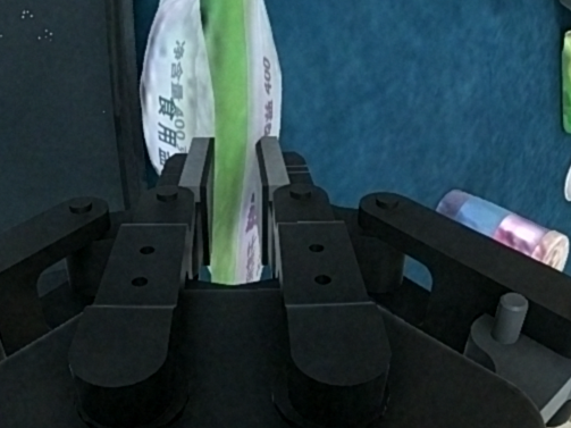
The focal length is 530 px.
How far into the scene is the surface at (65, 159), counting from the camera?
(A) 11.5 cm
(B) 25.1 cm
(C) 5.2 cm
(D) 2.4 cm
B
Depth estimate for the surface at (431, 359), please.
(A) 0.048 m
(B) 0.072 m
B
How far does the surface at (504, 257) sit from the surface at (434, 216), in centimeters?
1.9 cm.
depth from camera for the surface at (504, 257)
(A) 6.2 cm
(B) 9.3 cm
B
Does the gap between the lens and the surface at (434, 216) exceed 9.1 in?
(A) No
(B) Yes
A
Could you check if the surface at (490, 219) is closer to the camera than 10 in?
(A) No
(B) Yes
A
